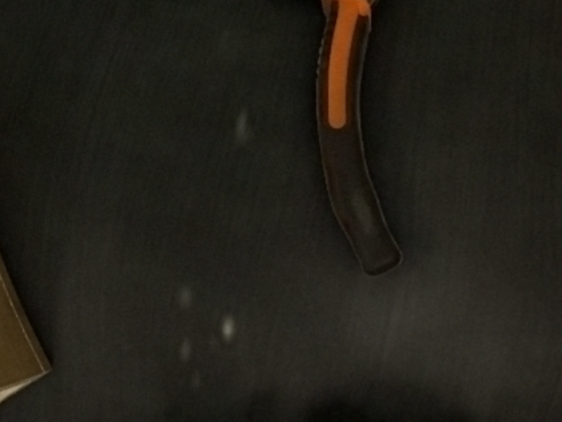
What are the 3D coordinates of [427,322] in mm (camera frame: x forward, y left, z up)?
(127, -43, -34)

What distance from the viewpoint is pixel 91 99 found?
150 millimetres

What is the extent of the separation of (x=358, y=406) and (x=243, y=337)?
4.1cm

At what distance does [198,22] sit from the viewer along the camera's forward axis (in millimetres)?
147

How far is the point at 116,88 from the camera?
149 millimetres

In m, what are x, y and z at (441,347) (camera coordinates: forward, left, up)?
(0.126, -0.047, -0.042)

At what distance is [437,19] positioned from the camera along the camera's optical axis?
0.445ft

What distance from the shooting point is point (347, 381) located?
129 millimetres

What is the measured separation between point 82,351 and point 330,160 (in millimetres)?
105

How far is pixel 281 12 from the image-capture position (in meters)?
0.14

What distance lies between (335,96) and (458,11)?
0.197ft

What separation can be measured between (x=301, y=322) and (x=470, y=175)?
0.224 ft

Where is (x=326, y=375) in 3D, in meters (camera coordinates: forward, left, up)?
(0.130, -0.013, -0.050)

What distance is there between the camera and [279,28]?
14.3 centimetres

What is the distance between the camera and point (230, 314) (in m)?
0.14

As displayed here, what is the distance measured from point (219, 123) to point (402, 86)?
5.9cm

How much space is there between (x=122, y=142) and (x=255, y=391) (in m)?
0.09

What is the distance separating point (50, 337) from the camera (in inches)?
5.66
